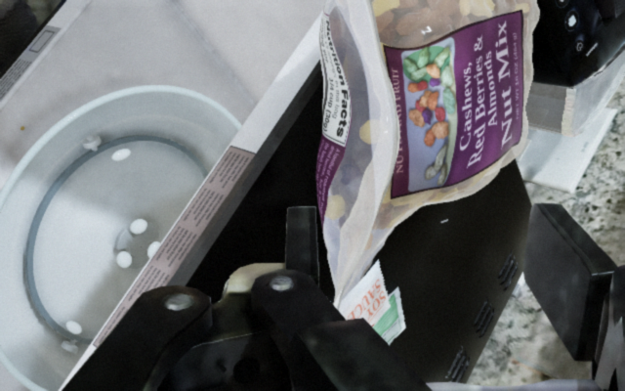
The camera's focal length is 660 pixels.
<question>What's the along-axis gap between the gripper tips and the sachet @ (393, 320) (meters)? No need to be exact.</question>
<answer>0.18 meters</answer>
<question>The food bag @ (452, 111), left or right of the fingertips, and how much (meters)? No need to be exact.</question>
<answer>right by 0.03 meters</answer>
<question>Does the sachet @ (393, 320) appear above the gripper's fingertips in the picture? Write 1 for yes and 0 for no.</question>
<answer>0</answer>
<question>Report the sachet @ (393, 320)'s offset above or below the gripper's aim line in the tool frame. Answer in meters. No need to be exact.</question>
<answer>down by 0.14 meters</answer>
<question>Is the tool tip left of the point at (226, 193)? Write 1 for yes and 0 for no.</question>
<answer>0</answer>
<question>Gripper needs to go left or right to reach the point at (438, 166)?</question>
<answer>right</answer>
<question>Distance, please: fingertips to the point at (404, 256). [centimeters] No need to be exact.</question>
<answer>21 centimeters</answer>
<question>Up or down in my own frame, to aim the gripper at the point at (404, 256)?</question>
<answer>down</answer>
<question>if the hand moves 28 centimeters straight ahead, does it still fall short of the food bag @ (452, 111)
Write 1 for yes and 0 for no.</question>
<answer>0</answer>
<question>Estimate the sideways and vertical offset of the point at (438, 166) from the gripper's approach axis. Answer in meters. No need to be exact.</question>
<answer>right by 0.03 meters / down by 0.02 meters</answer>
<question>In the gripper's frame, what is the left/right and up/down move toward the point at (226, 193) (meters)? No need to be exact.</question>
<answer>left by 0.06 meters / down by 0.03 meters</answer>
